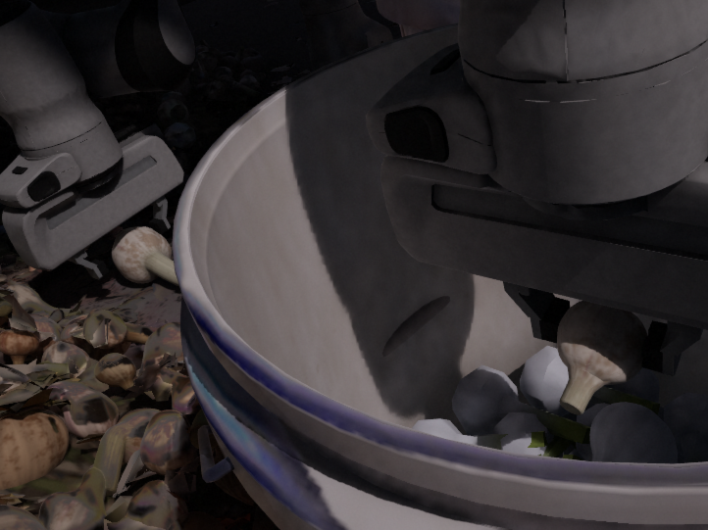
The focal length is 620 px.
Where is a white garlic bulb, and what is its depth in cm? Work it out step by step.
Position in the image: (597, 328)
Endpoints: (559, 354), (642, 367)
Apparent size = √((642 − 559)² + (367 − 354)²) = 84 px
Real size ≈ 3.9 cm
Depth = focal length × real size ÷ apparent size = 620 × 3.9 ÷ 84 = 28.8 cm
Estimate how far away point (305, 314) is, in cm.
29.9
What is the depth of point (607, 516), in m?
0.107
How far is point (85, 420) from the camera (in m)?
0.511
